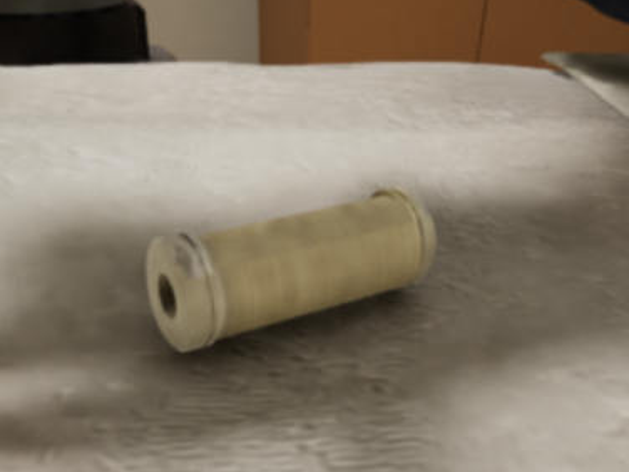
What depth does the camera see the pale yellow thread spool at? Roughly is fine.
0.12 m

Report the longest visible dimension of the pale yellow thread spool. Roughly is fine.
0.05 m

